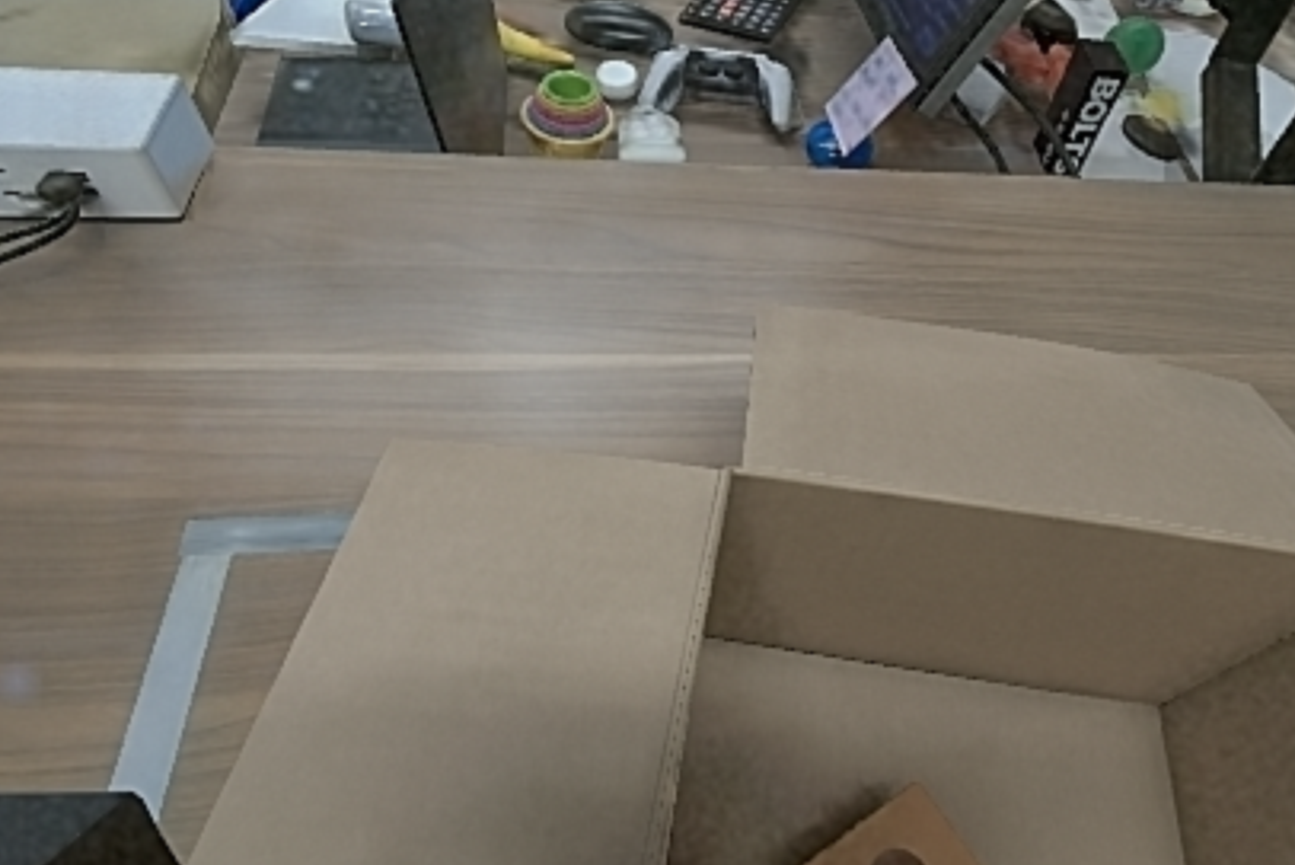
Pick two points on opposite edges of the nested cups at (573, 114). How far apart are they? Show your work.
True span: about 8.4 cm
Opposite edges: (520, 114), (611, 114)
Span in the image = 611 - 520 = 91 px
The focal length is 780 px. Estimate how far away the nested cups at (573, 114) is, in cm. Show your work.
Distance from the camera = focal length * true span / span in the image = 780 * 8.4 / 91 = 72.0 cm
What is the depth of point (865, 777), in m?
0.307
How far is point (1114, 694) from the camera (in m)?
0.334
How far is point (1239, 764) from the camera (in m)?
0.287
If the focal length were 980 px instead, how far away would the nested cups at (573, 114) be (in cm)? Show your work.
Distance from the camera = focal length * true span / span in the image = 980 * 8.4 / 91 = 90.5 cm
